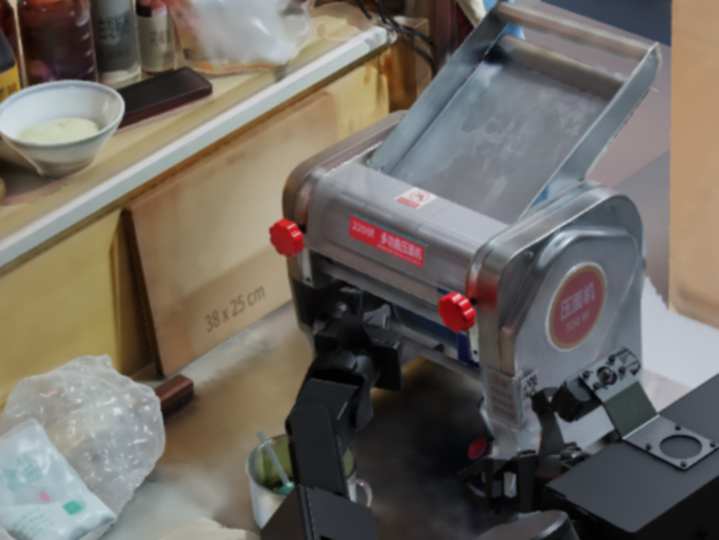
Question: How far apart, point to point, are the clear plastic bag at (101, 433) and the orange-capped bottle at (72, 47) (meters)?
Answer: My estimate is 0.52 m.

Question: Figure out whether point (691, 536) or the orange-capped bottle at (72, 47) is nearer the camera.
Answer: Point (691, 536) is closer to the camera.

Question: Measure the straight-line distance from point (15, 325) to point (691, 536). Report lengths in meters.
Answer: approx 1.13 m

